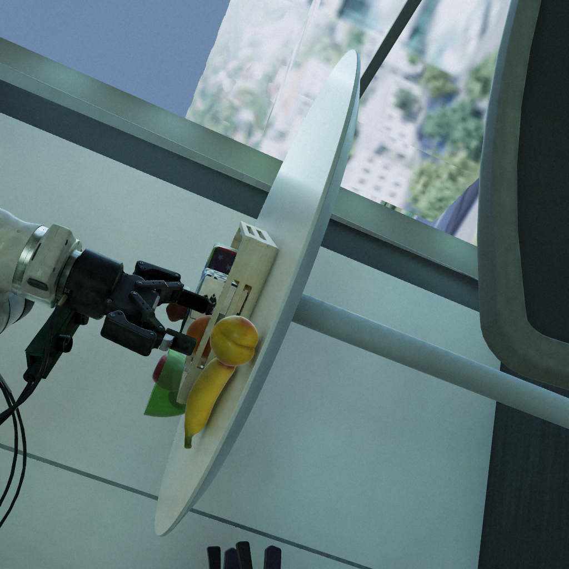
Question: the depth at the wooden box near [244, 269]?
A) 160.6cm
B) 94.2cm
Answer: B

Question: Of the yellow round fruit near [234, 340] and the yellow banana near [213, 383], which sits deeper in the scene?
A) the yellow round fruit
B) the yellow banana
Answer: B

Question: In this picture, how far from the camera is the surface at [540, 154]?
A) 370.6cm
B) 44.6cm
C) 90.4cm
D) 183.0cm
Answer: B

